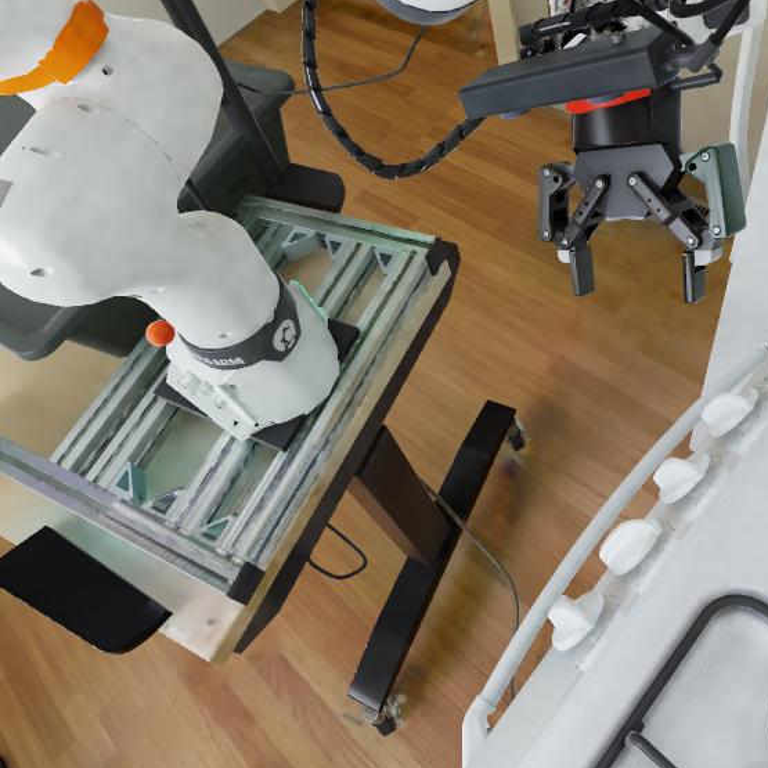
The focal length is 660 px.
[request] What would you say the width of the knob at (721, 413) is?
A) 6.8 centimeters
B) 1.4 centimeters
C) 0.6 centimeters
D) 3.1 centimeters
[reply] D) 3.1 centimeters
[request] Report the depth value at the knob at (721, 413).
A) 30.7 centimeters
B) 17.3 centimeters
C) 54.2 centimeters
[reply] C) 54.2 centimeters
[request] how long is the knob at (721, 413)
A) 9.8 centimeters
B) 44.6 centimeters
C) 4.6 centimeters
D) 20.9 centimeters
[reply] C) 4.6 centimeters
